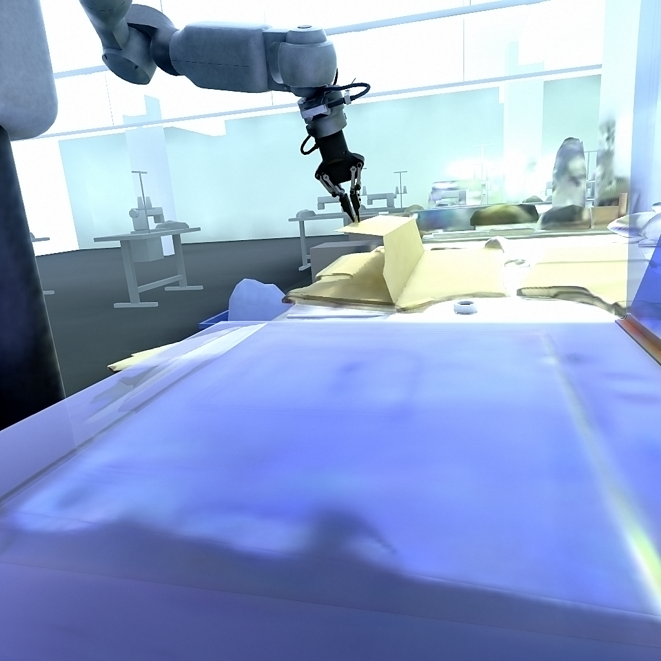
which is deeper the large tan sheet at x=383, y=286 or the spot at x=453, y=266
The spot at x=453, y=266.
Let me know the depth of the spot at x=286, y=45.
Approx. 75.9 cm.
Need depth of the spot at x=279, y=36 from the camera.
Approx. 77.0 cm.
